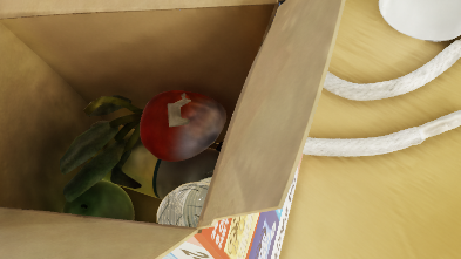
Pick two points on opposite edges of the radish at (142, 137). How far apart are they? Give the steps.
Physical size ≈ 16.6 cm
Edge pixels: (65, 153), (226, 121)
Size in the image = √((226 − 65)² + (153 − 121)²) = 164 px
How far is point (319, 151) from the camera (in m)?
0.50
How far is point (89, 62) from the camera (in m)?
0.43
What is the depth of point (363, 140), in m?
0.49
